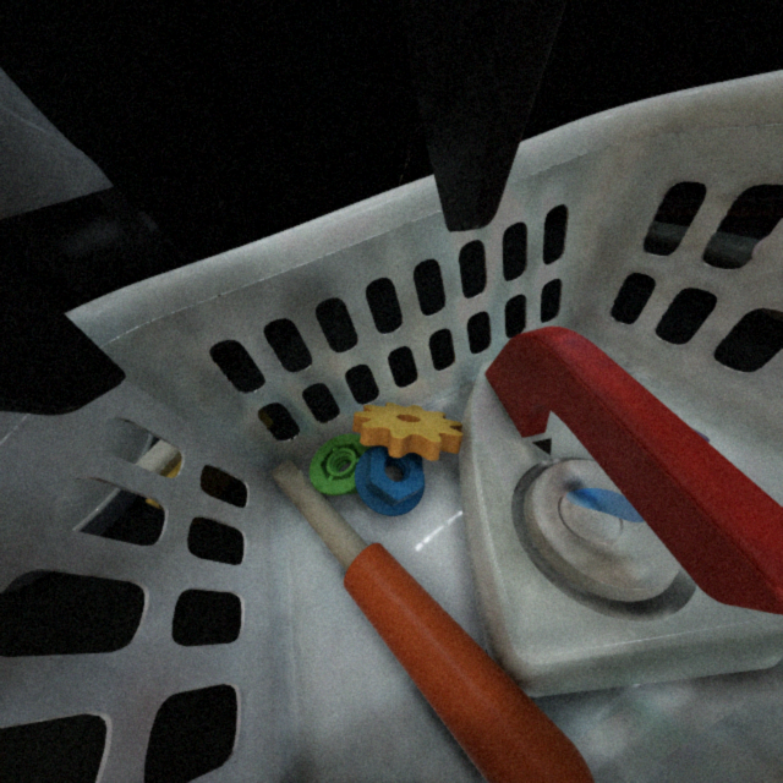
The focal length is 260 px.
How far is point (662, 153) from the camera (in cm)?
11.5
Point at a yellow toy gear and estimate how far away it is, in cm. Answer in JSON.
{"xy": [393, 419], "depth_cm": 13.0}
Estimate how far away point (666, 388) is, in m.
0.139
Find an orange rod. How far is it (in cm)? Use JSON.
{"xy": [521, 743], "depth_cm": 6.2}
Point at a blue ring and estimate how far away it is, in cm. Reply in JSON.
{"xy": [385, 503], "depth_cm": 11.9}
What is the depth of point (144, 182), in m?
0.336
